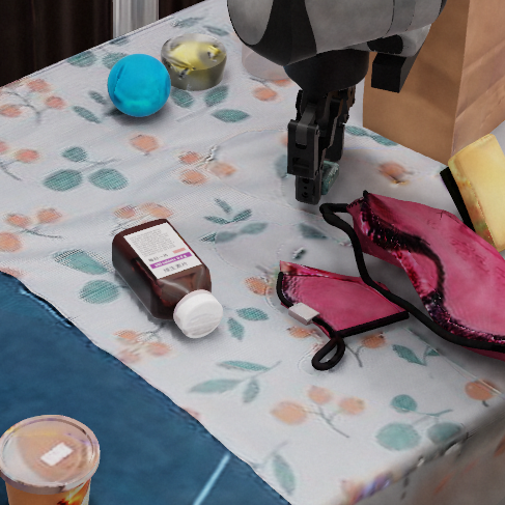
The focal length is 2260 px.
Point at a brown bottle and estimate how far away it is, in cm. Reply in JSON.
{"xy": [161, 288], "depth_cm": 185.9}
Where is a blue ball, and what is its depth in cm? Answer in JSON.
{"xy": [143, 95], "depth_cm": 207.6}
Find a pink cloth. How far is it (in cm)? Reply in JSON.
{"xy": [446, 263], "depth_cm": 189.5}
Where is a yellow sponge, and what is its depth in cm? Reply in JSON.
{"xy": [482, 162], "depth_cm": 197.3}
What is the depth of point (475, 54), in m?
2.025
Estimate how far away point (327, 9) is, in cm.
175.2
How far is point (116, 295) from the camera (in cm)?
190.7
